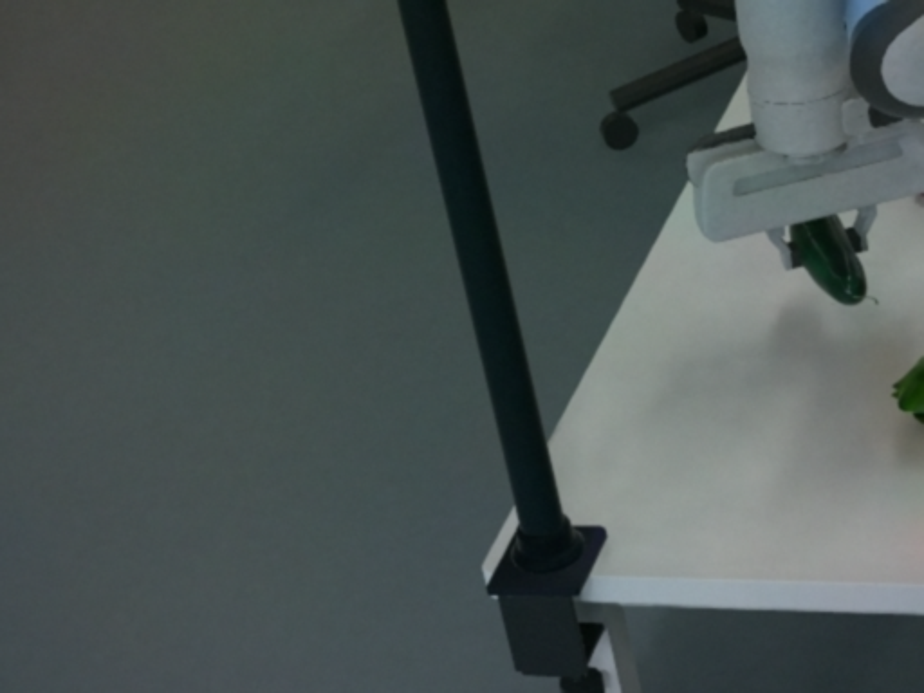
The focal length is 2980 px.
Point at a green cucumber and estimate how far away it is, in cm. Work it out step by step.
Location: (818, 244)
Edges: (808, 272), (855, 250)
Size in the image = √((855 − 808)² + (272 − 250)²) = 52 px
True size ≈ 4.2 cm
Distance from the camera = focal length × true size ÷ size in the image = 2980 × 4.2 ÷ 52 = 240.7 cm
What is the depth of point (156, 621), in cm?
372.8
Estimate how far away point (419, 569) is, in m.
3.708
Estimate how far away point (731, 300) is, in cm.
260.5
